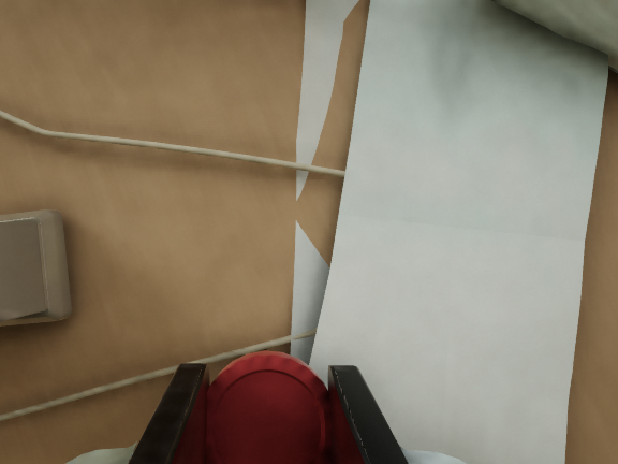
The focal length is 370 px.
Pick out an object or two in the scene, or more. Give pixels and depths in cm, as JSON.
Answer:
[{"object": "white wire hanger", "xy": [337, 172], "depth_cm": 12.0}]

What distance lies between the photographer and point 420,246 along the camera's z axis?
11.6 cm

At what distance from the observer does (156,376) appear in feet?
0.391

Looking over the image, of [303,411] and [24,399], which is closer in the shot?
[303,411]

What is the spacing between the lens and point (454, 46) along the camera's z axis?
122 millimetres

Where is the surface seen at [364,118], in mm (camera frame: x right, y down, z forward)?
(17, -36, 120)

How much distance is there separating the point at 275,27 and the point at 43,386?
0.151 meters

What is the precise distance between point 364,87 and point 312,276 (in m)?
0.063

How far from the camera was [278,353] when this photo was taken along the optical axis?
0.285 ft

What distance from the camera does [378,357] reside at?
0.110 m

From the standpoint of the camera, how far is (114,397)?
0.123 meters

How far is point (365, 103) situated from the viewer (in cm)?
12.1

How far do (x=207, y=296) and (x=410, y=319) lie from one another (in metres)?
0.065

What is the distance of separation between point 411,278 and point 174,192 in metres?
0.082

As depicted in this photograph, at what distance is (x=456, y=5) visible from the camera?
122 mm

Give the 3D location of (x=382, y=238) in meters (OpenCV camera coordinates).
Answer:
(0.022, 0.002, 0.117)

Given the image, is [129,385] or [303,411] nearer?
[303,411]
